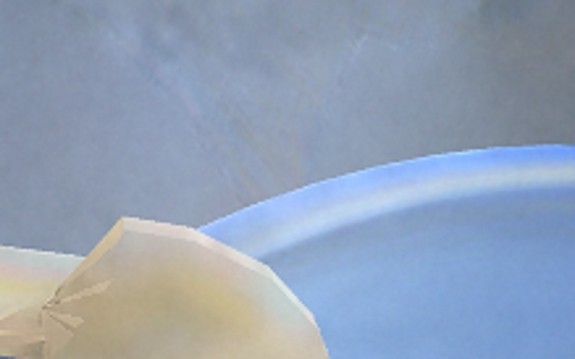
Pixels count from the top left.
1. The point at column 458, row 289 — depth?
approx. 19.5 cm
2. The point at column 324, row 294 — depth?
approx. 17.6 cm
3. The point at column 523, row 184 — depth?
approx. 15.8 cm
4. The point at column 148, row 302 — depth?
approx. 9.7 cm
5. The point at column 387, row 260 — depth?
approx. 16.7 cm
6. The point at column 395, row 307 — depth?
approx. 20.0 cm
